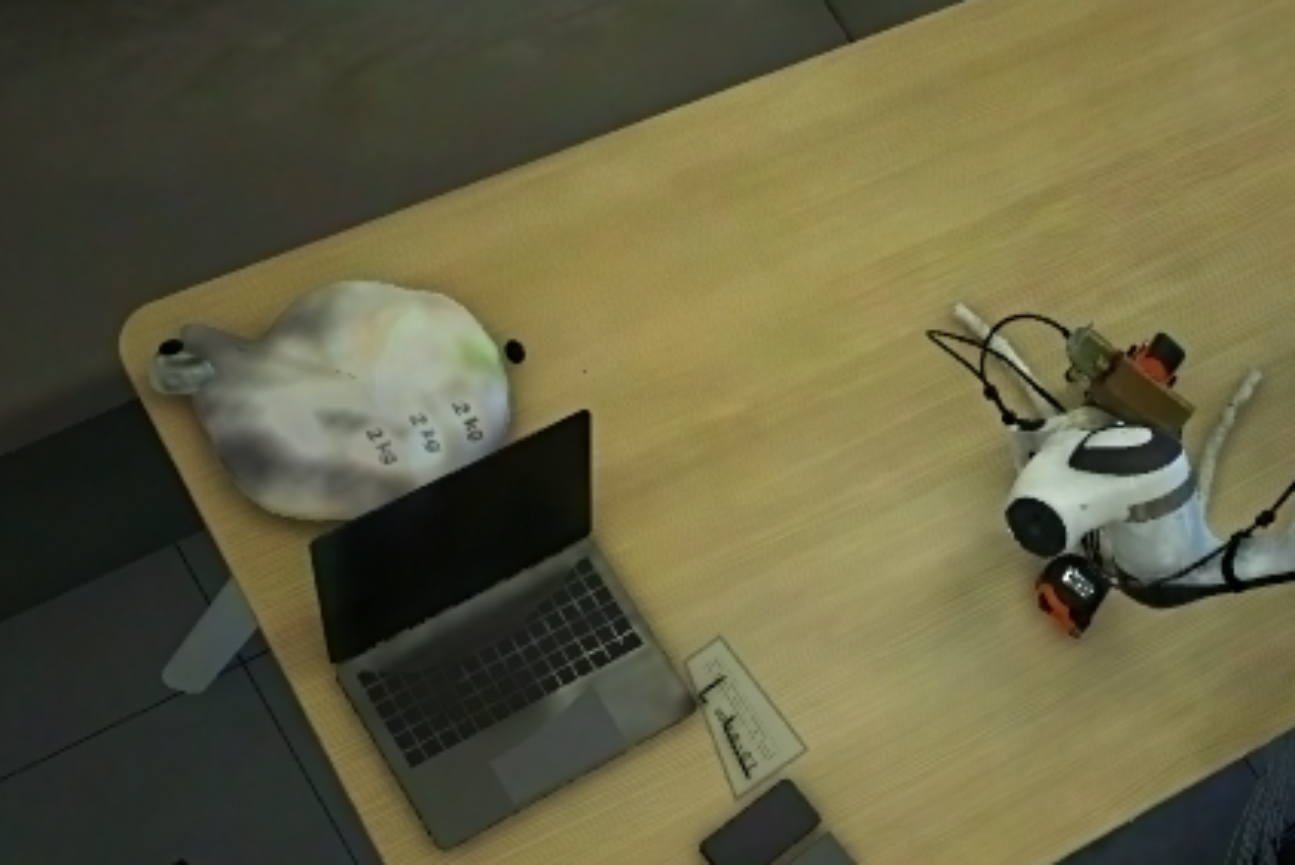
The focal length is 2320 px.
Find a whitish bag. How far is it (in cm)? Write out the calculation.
Position in the image: (340, 408)
Edge pixels: (211, 438), (500, 358)
Span in the image = √((500 − 211)² + (438 − 358)²) = 300 px
Physical span ≈ 29.0 cm
Depth = focal length × physical span ÷ span in the image = 2320 × 29.0 ÷ 300 = 224.3 cm
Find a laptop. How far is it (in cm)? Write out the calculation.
Position in the image: (493, 713)
Edge pixels: (351, 708), (619, 579)
Span in the image = √((619 − 351)² + (708 − 579)²) = 297 px
Physical span ≈ 28.8 cm
Depth = focal length × physical span ÷ span in the image = 2320 × 28.8 ÷ 297 = 225.0 cm
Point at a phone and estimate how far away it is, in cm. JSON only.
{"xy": [765, 842], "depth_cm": 223.6}
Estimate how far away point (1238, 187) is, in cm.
269.6
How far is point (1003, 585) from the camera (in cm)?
242.1
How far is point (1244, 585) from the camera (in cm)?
223.6
